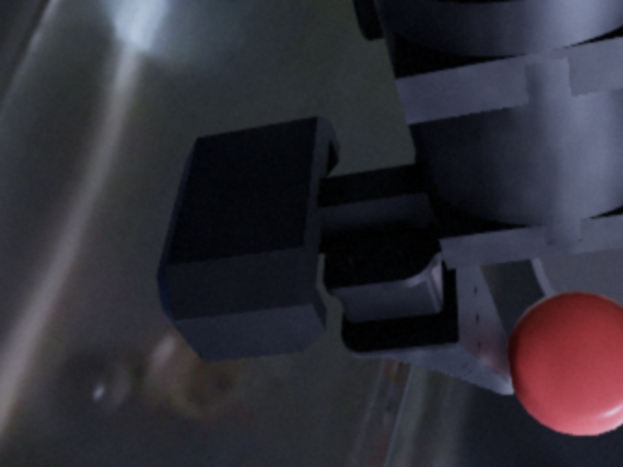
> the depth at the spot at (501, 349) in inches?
Roughly 9 in from the viewpoint.
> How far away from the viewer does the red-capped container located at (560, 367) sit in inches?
That's 9 in.
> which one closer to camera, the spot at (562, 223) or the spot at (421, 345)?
Looks like the spot at (562, 223).
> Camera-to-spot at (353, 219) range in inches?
8 in.
